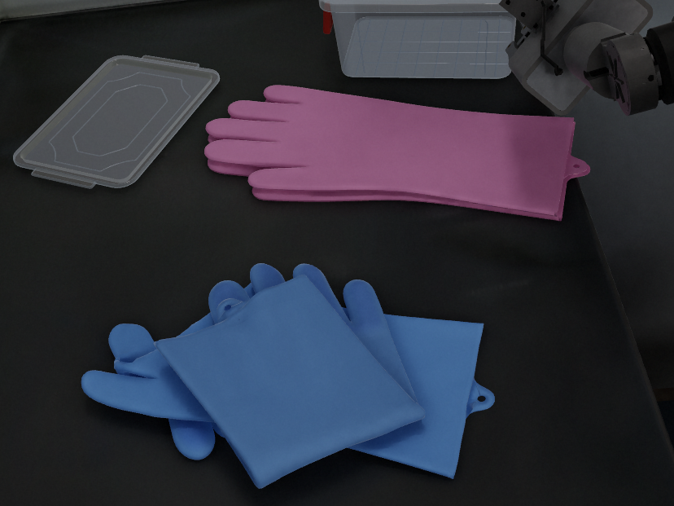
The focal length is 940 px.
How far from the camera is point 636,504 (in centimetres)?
57.8

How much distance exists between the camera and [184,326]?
71.8 cm

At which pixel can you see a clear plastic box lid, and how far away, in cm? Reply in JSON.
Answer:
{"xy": [127, 135], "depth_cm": 89.7}

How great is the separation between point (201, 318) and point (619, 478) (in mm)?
323

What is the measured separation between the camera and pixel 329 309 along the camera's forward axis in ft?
2.21

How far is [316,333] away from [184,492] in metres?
0.14

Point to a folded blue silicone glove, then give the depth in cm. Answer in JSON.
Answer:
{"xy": [279, 354], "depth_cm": 64.1}

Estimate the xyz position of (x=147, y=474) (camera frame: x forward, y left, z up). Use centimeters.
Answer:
(62.5, 12.7, -14.8)

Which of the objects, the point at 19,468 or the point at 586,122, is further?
the point at 586,122

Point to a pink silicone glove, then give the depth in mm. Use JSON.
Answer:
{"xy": [334, 195], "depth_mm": 803}

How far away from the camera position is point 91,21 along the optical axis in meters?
1.07

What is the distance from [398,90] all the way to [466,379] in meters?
0.36

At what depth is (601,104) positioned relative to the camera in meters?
1.23

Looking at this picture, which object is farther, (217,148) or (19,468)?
(217,148)

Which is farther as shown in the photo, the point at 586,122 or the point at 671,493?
the point at 586,122

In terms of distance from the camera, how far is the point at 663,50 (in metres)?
0.54

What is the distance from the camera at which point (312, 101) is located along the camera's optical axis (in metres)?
0.89

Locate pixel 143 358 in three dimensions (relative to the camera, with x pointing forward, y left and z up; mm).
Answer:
(664, 138, -75)

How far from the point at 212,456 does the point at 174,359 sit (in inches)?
2.76

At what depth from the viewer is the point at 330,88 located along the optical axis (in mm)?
928
